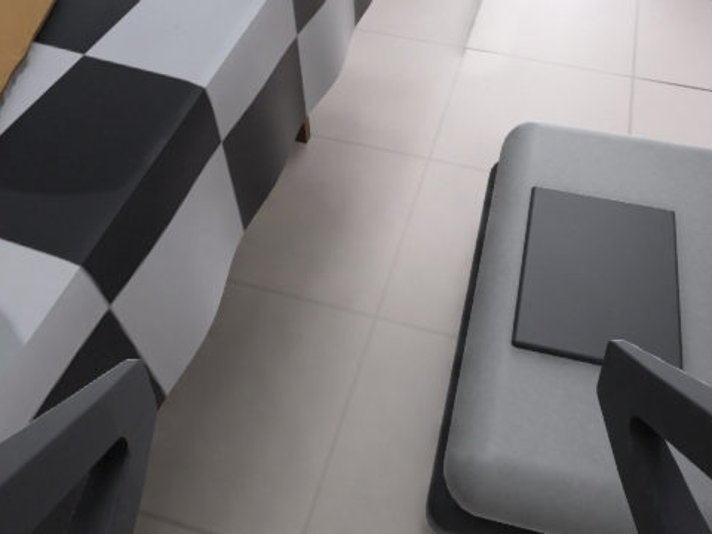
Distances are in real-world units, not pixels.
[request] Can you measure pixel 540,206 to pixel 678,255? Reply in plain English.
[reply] Pixel 540,206 and pixel 678,255 are 144 millimeters apart.
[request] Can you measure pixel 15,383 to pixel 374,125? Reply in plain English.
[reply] Pixel 15,383 and pixel 374,125 are 796 millimeters apart.
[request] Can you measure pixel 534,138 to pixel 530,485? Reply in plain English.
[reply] Pixel 534,138 and pixel 530,485 are 398 millimeters apart.
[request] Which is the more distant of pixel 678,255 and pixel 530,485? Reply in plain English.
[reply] Ranking pixel 678,255 and pixel 530,485 by depth, the farther comes out as pixel 678,255.
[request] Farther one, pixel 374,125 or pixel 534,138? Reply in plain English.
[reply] Of the two, pixel 374,125 and pixel 534,138, the farther is pixel 374,125.
